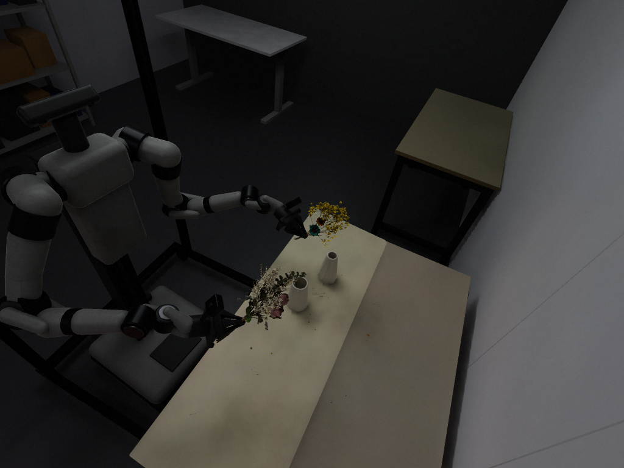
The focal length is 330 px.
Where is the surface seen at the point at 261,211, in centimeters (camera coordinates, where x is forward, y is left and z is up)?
(121.5, 18.5, 8.3)

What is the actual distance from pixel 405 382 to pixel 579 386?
54.1 centimetres

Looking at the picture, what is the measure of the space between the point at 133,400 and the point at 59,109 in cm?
145.7

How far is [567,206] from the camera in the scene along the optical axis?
102.0 centimetres

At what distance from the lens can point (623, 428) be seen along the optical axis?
1.650ft

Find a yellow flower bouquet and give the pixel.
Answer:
(313, 231)

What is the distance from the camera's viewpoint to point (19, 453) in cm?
147.0

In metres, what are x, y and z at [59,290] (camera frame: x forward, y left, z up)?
(2.017, 1.527, -0.344)

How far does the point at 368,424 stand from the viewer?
99.5cm

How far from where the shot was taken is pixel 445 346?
1.201m

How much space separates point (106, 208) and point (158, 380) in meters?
0.938

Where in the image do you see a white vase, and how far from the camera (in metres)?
(330, 276), 1.292 metres

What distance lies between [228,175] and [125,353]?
1.741 meters

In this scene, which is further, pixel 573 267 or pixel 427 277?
pixel 427 277

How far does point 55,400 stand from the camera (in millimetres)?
1624

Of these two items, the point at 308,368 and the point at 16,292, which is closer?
the point at 16,292

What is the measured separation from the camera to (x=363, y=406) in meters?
1.029

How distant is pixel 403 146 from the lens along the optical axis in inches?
84.38

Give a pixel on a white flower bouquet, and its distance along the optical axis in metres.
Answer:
(275, 309), 0.853 metres

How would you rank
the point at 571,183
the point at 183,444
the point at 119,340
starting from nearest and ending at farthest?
the point at 183,444, the point at 571,183, the point at 119,340
